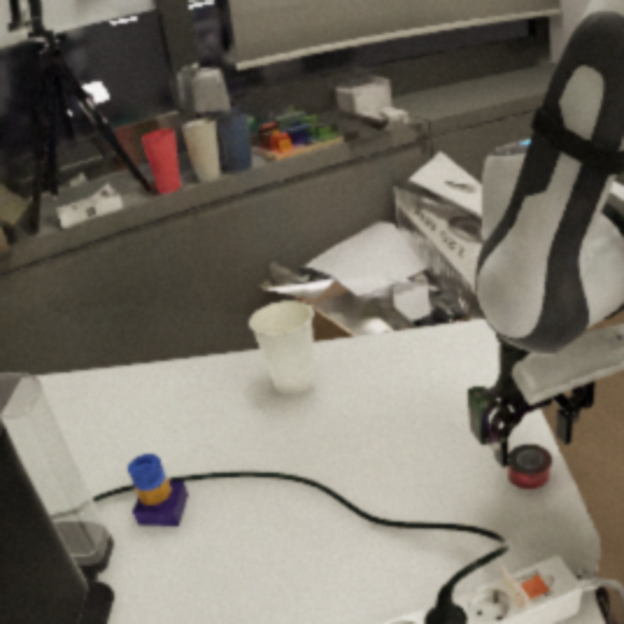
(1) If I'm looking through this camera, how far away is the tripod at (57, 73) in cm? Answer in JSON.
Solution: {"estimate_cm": 154.3}
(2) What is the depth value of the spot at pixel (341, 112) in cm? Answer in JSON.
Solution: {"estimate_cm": 206.6}
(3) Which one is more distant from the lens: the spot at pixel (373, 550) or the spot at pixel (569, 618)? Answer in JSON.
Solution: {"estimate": "spot at pixel (373, 550)"}
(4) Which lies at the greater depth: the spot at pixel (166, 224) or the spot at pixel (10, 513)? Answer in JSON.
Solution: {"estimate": "spot at pixel (166, 224)"}
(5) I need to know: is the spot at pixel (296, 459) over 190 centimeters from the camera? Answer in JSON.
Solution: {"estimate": false}
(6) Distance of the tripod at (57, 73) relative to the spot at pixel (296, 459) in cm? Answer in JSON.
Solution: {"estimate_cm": 120.7}
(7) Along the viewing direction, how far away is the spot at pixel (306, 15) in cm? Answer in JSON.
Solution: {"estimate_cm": 192.5}
